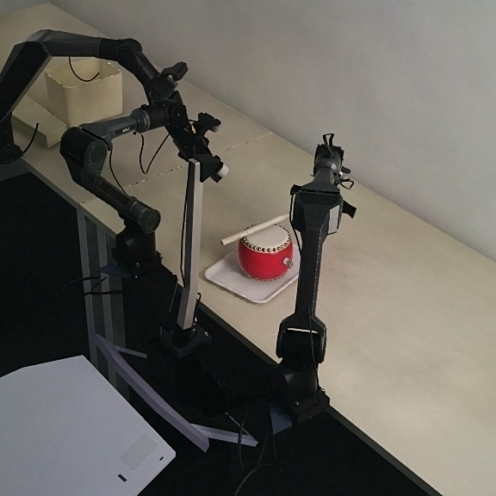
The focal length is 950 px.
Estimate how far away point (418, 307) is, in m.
2.29
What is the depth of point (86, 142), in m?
2.04
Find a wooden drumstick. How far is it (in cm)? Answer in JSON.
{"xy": [251, 230], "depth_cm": 233.6}
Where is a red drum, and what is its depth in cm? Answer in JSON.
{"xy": [265, 254], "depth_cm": 230.3}
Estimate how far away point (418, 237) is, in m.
2.54
